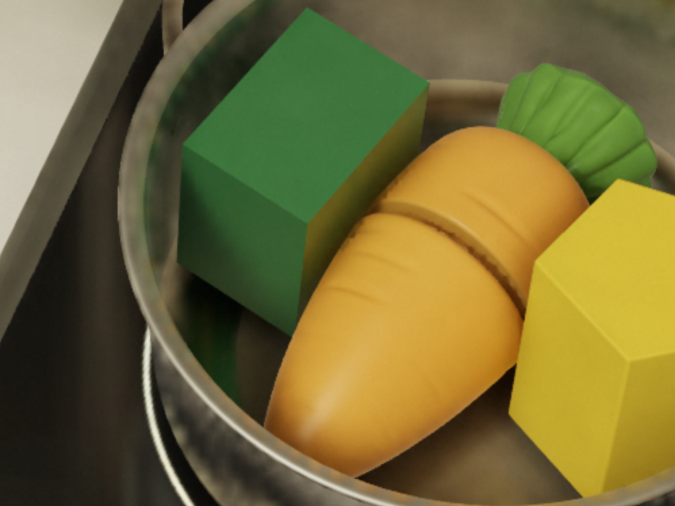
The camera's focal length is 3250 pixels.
Query: How far is the carrot at pixel (x=357, y=371) from me, looking through this camera, in centimetres?
Result: 54.1 cm
Query: From this vantage point, how far off is the surface at (x=211, y=233), in centimetres?
Result: 56.5 cm
Query: More than 30 cm between the camera and the surface at (x=134, y=471)?
Result: Yep
Query: What's the distance from my viewpoint to the surface at (x=11, y=61), in centimetres?
Result: 61.8 cm
Query: Give me the depth of the surface at (x=356, y=186). Answer in centimetres.
Result: 55.5 cm
